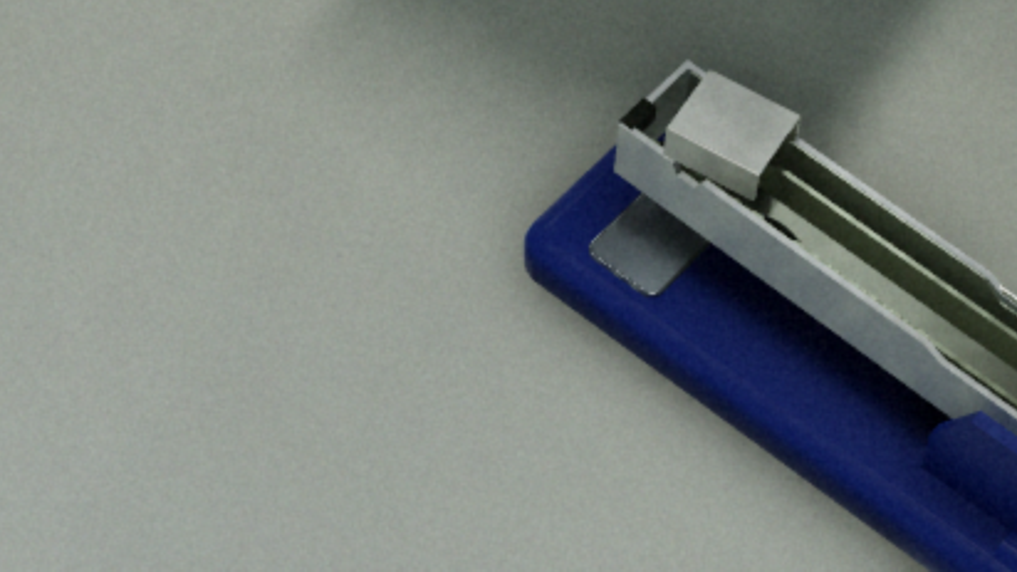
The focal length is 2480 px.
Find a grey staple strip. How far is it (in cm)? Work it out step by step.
Position in the image: (708, 139)
Opposite edges: (680, 109), (772, 155)
Size in the image = sqrt((772 - 680)^2 + (155 - 109)^2) = 103 px
Physical size ≈ 1.4 cm
Distance from the camera = focal length * physical size / size in the image = 2480 * 1.4 / 103 = 33.7 cm
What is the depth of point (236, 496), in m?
0.344
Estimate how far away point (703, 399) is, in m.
0.349
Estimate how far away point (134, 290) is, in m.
0.363
